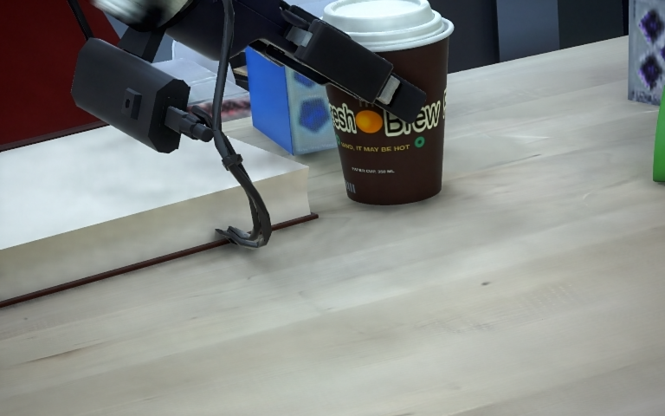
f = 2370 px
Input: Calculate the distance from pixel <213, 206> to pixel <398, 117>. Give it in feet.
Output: ~0.4 feet
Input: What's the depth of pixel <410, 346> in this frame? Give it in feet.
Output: ~4.2 feet
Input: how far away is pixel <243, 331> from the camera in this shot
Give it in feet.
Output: ~4.3 feet
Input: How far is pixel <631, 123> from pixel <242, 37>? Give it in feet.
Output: ~1.1 feet
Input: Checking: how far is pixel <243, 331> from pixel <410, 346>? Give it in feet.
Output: ~0.3 feet
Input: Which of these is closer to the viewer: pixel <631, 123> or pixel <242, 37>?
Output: pixel <242, 37>
